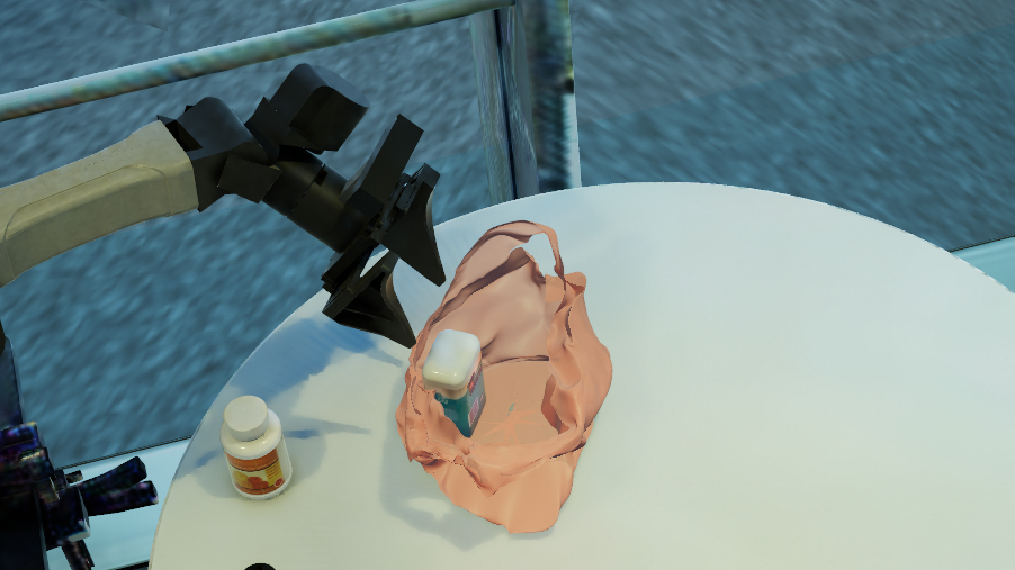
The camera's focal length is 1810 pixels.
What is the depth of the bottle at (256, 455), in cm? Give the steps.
Real size ≈ 5.5 cm
Edge pixels: (227, 465), (286, 447)
Apparent size = √((286 - 227)² + (465 - 447)²) = 62 px
Depth = focal length · real size / apparent size = 1810 · 5.5 / 62 = 160.6 cm
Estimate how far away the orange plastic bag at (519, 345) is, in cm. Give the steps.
Real size ≈ 25.7 cm
Edge pixels: (459, 506), (558, 242)
Apparent size = √((558 - 459)² + (506 - 242)²) = 282 px
Depth = focal length · real size / apparent size = 1810 · 25.7 / 282 = 165.0 cm
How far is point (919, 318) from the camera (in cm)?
173.3
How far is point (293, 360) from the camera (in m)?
1.77
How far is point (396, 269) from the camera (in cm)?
183.9
